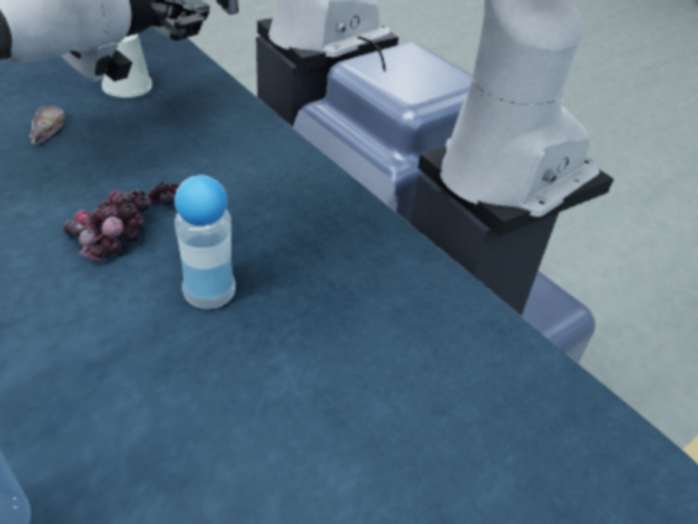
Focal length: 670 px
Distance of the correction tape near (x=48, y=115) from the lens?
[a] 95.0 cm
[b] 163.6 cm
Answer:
a
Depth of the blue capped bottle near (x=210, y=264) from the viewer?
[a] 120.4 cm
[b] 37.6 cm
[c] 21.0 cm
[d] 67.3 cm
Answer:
d
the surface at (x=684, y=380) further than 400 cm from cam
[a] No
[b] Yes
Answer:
a
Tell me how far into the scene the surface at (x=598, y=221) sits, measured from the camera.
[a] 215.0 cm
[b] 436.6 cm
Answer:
a
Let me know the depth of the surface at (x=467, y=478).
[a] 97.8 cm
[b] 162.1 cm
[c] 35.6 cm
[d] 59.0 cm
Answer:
d
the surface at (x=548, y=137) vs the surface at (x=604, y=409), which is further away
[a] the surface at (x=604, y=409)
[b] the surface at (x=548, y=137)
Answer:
b
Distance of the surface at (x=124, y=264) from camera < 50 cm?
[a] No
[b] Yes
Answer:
a
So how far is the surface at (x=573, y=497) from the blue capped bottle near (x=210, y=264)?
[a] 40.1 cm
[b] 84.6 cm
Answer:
a
